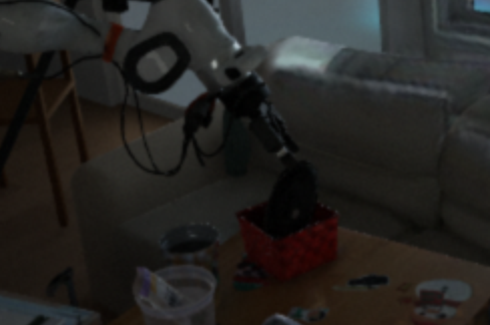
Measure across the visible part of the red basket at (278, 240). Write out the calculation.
True span: about 16.7 cm
Endpoints: (245, 249), (337, 225)
Span in the image = sqrt((337 - 245)^2 + (249 - 225)^2) = 95 px
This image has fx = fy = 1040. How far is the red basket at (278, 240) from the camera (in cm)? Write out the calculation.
Distance from the camera = focal length * true span / span in the image = 1040 * 16.7 / 95 = 182.8 cm
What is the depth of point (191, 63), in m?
1.677
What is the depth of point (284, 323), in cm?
157.4
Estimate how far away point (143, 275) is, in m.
1.492
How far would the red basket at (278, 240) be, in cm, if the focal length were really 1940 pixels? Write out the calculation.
Distance from the camera = focal length * true span / span in the image = 1940 * 16.7 / 95 = 341.0 cm
